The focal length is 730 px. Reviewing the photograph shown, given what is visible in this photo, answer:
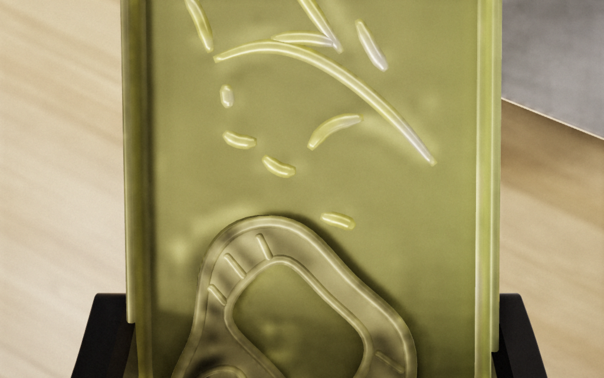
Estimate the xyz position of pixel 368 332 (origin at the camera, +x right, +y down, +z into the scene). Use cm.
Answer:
(1.0, 2.2, 11.1)

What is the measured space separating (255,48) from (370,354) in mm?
50

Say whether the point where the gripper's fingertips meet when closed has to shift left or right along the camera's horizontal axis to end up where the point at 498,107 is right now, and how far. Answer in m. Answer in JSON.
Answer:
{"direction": "right", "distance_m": 0.027}

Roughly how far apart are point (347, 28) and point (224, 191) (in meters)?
0.03

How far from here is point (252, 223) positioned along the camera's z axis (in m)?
0.11

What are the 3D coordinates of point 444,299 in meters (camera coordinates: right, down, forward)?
(0.022, 0.017, 0.111)

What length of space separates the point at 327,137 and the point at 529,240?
17.0 cm

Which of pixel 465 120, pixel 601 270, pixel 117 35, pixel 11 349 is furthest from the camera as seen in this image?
pixel 11 349

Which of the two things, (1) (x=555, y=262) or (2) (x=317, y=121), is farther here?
(1) (x=555, y=262)

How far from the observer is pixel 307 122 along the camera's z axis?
0.11m

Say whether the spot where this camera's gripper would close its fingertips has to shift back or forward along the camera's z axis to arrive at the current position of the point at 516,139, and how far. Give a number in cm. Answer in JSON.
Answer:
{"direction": "forward", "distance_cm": 12.9}

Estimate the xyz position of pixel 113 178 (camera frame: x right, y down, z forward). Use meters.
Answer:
(-0.076, -0.004, 0.295)

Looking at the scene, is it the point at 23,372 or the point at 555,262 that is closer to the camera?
the point at 555,262

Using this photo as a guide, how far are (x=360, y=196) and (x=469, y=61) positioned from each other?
0.03 m

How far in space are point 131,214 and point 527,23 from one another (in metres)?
0.15

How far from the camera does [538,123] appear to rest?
25.5 cm

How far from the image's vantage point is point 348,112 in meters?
0.11

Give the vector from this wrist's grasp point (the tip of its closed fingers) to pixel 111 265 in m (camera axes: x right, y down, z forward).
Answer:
(-0.080, 0.009, 0.172)

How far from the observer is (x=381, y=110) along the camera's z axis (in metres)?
0.11

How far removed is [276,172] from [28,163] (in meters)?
0.22

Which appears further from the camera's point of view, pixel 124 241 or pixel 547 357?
pixel 124 241

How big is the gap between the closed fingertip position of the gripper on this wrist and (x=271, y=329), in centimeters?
1.5

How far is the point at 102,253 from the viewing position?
30.0 centimetres

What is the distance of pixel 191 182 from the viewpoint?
0.11 metres

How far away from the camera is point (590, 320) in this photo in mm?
259

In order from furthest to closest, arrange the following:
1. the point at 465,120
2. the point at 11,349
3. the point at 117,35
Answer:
the point at 11,349 → the point at 117,35 → the point at 465,120

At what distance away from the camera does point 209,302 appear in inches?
4.44
